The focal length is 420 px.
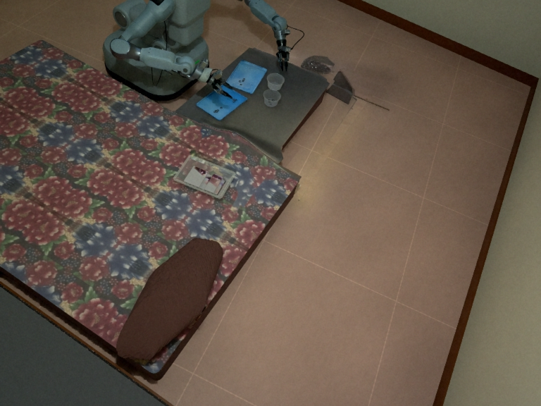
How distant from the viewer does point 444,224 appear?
262.9 cm

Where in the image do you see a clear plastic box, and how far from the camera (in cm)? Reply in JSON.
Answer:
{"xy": [191, 158], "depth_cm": 236.7}

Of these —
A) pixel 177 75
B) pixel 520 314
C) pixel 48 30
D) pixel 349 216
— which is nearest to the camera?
pixel 520 314

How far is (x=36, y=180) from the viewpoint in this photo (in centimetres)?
218.2

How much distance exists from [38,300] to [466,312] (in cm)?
216.1

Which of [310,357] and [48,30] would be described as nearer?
[310,357]

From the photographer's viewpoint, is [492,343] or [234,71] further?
[234,71]

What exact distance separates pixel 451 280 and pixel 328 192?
88.1 centimetres

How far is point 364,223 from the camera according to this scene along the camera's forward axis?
2.542 m

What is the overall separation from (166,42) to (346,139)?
4.435 feet

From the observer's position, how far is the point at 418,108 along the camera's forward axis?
325.1cm

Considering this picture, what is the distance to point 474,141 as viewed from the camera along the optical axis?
312.6 cm

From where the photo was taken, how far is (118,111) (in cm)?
255.0

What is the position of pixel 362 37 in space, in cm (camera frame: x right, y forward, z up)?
(81.5, 371.5, 147.1)

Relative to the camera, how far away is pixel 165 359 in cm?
177.2

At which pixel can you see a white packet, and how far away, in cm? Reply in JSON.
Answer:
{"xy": [192, 176], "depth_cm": 232.1}

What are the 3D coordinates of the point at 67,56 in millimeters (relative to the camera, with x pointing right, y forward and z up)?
(-1336, 2763, 964)

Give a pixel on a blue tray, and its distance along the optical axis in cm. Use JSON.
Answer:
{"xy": [252, 76], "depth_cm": 291.8}

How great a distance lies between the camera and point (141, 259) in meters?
2.017

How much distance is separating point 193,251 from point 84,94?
52.97 inches
